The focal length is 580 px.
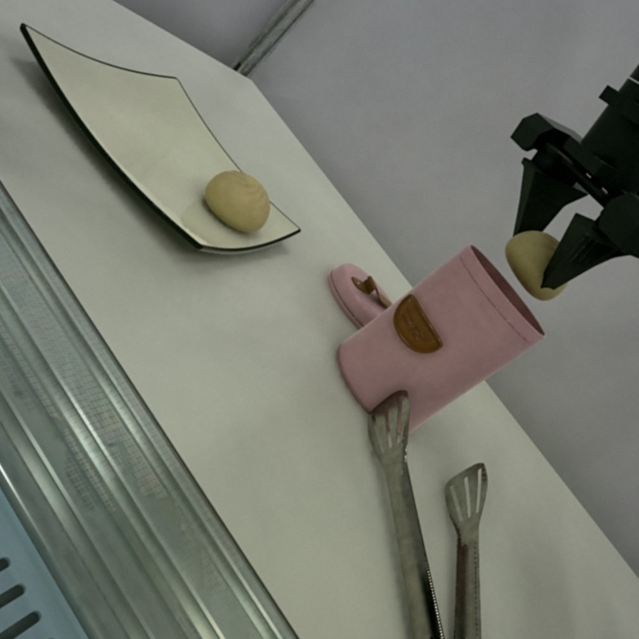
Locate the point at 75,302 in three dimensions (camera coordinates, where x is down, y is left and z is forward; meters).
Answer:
(-0.009, 0.134, 0.316)

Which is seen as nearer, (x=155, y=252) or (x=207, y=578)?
(x=207, y=578)

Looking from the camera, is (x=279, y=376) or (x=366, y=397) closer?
(x=279, y=376)

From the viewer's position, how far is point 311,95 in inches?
40.97

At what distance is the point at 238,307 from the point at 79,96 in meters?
0.203

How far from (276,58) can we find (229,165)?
55.4 cm

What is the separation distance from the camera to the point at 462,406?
741mm

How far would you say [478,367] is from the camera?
48.2cm

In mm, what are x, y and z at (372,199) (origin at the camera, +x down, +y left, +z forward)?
(-211, -94, 1016)

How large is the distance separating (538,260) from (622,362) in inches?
20.94

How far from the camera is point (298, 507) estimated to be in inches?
13.84

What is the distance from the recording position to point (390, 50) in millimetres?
979

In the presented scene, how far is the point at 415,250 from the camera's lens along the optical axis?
0.995 meters

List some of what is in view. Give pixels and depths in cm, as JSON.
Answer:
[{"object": "beige round food", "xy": [226, 191], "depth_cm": 49.5}, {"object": "white plate", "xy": [144, 115], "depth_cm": 53.7}, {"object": "pink container", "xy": [377, 360], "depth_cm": 50.1}]

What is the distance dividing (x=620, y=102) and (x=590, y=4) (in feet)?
1.921

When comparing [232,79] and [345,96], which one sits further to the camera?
[345,96]

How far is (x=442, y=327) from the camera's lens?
1.555 feet

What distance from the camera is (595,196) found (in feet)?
1.437
